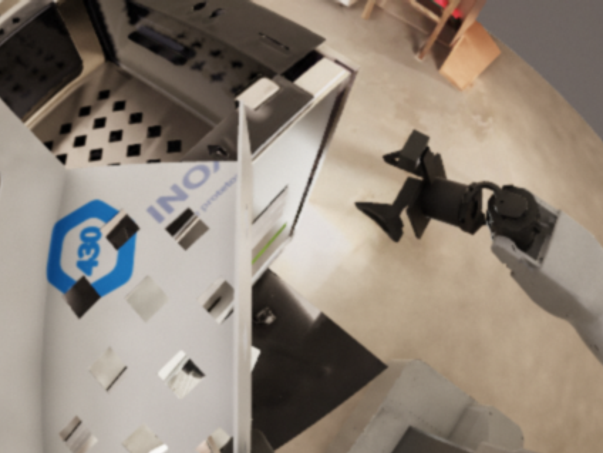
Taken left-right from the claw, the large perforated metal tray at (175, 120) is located 73 mm left.
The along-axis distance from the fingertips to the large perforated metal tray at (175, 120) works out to 281 mm.
